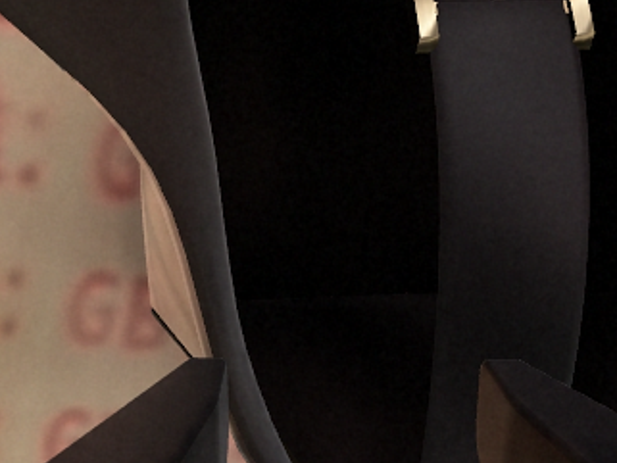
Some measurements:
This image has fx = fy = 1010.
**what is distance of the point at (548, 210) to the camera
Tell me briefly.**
Depth: 6.1 in.

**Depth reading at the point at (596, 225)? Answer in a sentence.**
That's 9.5 in.

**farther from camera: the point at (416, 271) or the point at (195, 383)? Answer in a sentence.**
It would be the point at (416, 271).

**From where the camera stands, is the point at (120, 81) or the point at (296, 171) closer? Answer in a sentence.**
The point at (120, 81) is in front.

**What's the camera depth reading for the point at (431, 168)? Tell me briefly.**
Around 10.7 in.

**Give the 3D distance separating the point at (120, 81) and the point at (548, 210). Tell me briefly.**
Estimated: 2.6 in.

